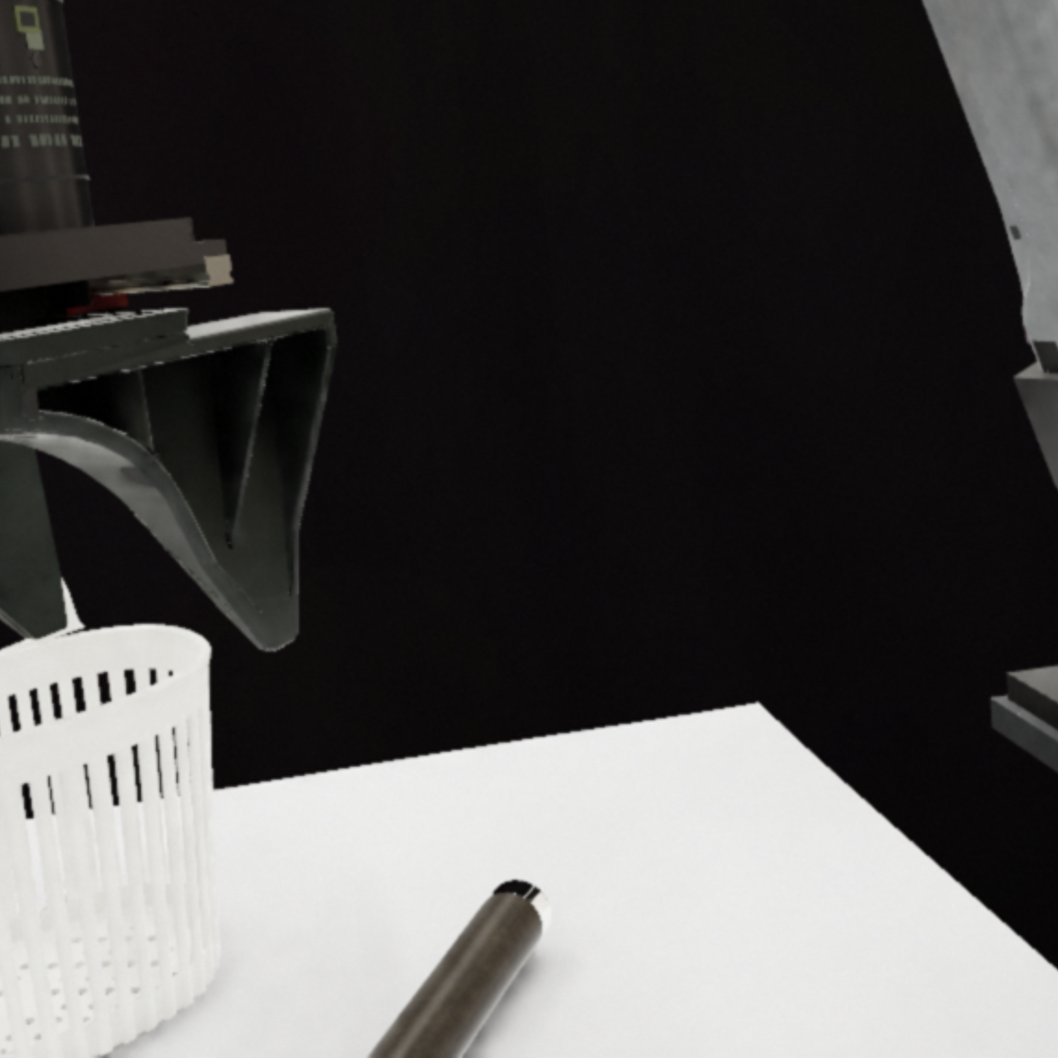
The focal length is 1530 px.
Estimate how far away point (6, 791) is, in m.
0.38
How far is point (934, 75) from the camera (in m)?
1.39
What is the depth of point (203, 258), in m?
0.34
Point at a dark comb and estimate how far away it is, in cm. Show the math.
Pixel: (489, 938)
Opposite edges: (438, 961), (495, 1005)
Apparent size = sqrt((495 - 438)^2 + (1005 - 961)^2) = 72 px
Real size ≈ 1.8 cm
Distance from the camera = focal length * real size / apparent size = 1530 * 1.8 / 72 = 38.2 cm
